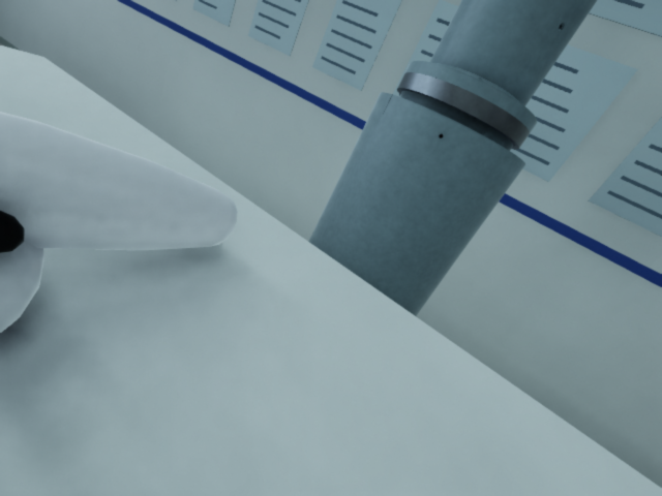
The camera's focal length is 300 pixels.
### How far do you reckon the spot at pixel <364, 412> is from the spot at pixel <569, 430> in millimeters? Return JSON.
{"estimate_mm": 134}

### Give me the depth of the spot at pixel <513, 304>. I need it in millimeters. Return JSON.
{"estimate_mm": 1313}

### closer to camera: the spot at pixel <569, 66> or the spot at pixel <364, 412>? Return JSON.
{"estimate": "spot at pixel <364, 412>"}

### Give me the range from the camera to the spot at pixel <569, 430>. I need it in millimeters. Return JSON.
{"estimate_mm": 163}

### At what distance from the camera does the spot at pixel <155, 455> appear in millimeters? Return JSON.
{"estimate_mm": 75}

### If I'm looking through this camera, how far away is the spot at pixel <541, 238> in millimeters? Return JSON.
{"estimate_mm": 1217}

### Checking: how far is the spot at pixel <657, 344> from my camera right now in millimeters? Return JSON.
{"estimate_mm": 1125}

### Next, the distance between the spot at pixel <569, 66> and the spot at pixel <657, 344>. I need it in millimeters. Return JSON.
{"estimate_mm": 1094}

